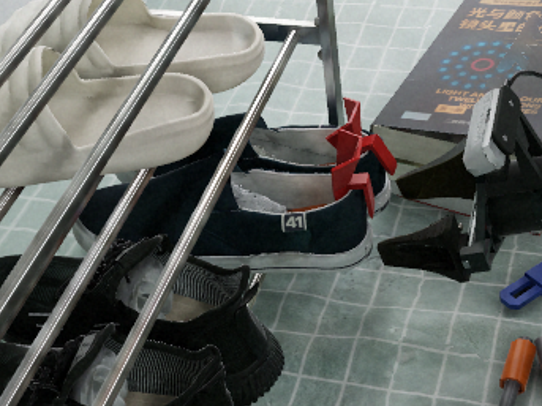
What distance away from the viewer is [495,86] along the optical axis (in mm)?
1109

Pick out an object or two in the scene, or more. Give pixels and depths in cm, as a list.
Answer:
- heel guide (343, 176): 92.4 cm

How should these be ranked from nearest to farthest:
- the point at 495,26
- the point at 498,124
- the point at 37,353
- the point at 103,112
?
the point at 37,353, the point at 498,124, the point at 103,112, the point at 495,26

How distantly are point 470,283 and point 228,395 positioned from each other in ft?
1.083

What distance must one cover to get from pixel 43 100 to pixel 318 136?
1.249 ft

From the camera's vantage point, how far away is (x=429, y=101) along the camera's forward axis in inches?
43.84

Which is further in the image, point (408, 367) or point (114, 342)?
point (408, 367)

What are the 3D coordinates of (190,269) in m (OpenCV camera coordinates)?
(-0.064, 0.053, 0.914)

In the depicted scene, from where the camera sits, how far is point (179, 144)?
0.875 metres

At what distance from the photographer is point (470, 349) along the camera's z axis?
0.985 m

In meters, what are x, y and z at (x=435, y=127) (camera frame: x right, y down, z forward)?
(0.155, -0.072, 1.077)

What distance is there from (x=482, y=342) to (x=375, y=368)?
9.7 cm

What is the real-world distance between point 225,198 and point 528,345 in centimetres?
28.4

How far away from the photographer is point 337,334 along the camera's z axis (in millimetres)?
1016

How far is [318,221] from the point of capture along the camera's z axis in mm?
942

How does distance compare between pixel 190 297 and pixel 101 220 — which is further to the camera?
pixel 101 220

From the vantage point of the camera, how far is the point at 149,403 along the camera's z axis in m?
0.855

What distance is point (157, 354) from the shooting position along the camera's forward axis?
2.769 feet
